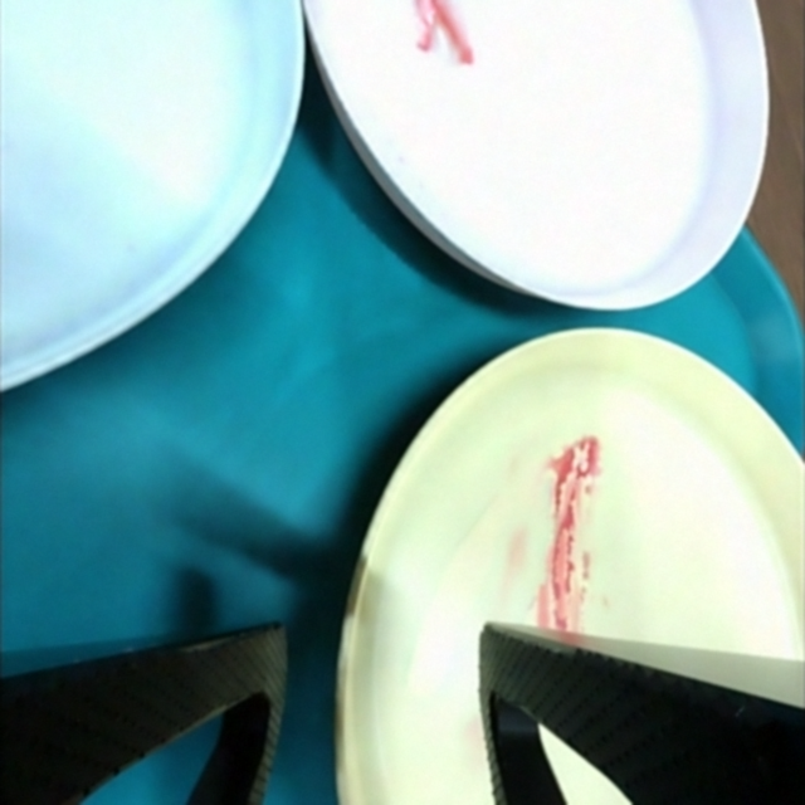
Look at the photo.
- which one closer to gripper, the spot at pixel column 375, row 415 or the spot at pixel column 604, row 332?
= spot at pixel column 375, row 415
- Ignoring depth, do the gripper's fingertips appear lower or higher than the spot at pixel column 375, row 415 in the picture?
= lower
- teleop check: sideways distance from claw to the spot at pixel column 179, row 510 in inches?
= 1.8 left
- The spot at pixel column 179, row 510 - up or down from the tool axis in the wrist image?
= up
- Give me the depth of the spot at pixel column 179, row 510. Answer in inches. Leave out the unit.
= 4.0
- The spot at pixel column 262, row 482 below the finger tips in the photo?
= no
